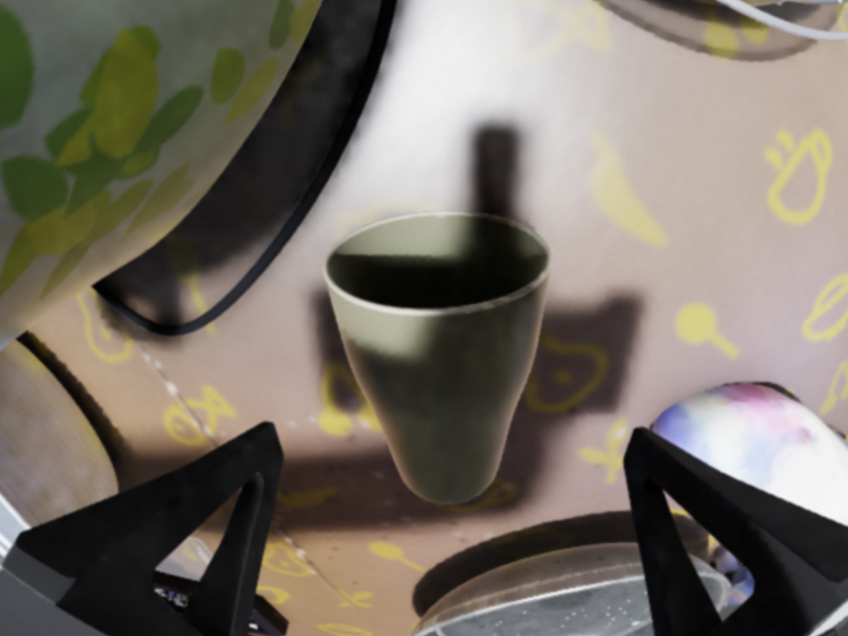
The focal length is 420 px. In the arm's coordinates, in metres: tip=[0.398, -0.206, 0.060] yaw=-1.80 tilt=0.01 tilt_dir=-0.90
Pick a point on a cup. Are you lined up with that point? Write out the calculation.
Cup: pixel (449, 406)
Where the gripper would land: (454, 401)
Offset right in the image ≈ -0.001 m
Offset up in the image ≈ -0.002 m
Image right, in the arm's axes = (cos(yaw), sin(yaw)) = (cos(-1.80), sin(-1.80)) = (-0.227, -0.974)
Image up, in the arm's axes = (-sin(yaw), cos(yaw)) = (0.974, -0.227)
Move = offset right × image right + offset up × image up = -0.001 × (-0.227, -0.974) + (-0.002) × (0.974, -0.227) = (-0.002, 0.001) m
Goal = tip + move = (0.398, -0.206) + (-0.002, 0.001) = (0.396, -0.205) m
Length of the move = √((-0.002)² + 0.001²) = 0.002 m
Lined up (within 0.02 m)? 0.002 < 0.02, so yes
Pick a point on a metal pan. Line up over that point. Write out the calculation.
Metal pan: pixel (512, 576)
Where the gripper would land: (454, 401)
Offset right in the image ≈ 0.042 m
Offset up in the image ≈ -0.172 m
Image right, in the arm's axes = (cos(yaw), sin(yaw)) = (cos(-1.80), sin(-1.80)) = (-0.227, -0.974)
Image up, in the arm's axes = (-sin(yaw), cos(yaw)) = (0.974, -0.227)
Move = offset right × image right + offset up × image up = 0.042 × (-0.227, -0.974) + (-0.172) × (0.974, -0.227) = (-0.177, -0.002) m
Goal = tip + move = (0.398, -0.206) + (-0.177, -0.002) = (0.221, -0.208) m
Length of the move = √((-0.177)² + (-0.002)²) = 0.177 m
Lined up before the move (within 0.02 m)? 0.177 ≥ 0.02, so no
